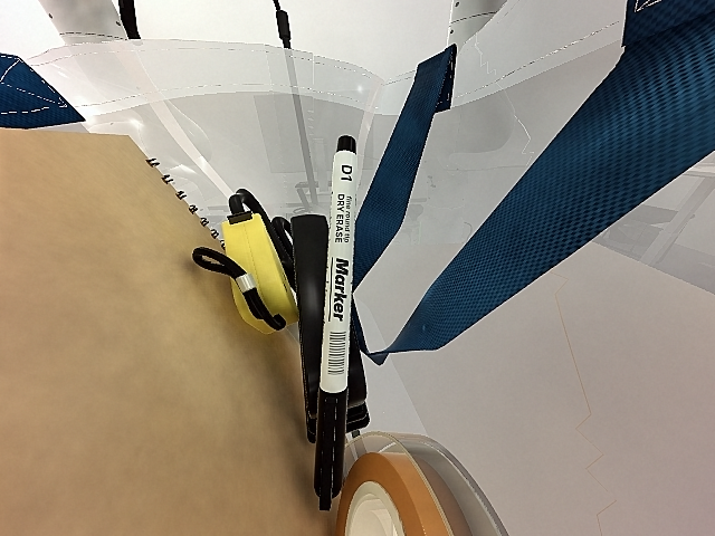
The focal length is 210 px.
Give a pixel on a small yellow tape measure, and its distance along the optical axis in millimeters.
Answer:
(268, 302), 89 millimeters

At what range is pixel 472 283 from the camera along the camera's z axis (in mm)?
76

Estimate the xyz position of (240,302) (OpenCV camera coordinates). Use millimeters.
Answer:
(-48, 14, 86)

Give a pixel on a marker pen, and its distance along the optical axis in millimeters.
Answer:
(333,290), 78 millimeters

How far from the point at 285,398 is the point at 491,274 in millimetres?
105

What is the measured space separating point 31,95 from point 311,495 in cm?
20.6

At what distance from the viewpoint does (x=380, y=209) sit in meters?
0.159

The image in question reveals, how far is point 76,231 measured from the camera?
0.159ft

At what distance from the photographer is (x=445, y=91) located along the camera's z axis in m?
0.125

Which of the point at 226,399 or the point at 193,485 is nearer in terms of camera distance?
the point at 193,485

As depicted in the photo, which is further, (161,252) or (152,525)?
(161,252)

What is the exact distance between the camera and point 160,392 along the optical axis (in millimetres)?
46

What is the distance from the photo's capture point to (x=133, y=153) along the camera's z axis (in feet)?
0.306

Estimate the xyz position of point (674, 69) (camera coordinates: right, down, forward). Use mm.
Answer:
(74, -46, 49)

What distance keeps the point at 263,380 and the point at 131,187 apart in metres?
0.091

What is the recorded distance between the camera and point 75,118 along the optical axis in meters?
0.103

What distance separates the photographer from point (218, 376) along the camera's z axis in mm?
66

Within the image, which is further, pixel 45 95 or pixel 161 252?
pixel 45 95

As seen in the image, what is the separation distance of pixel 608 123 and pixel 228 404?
0.134 m
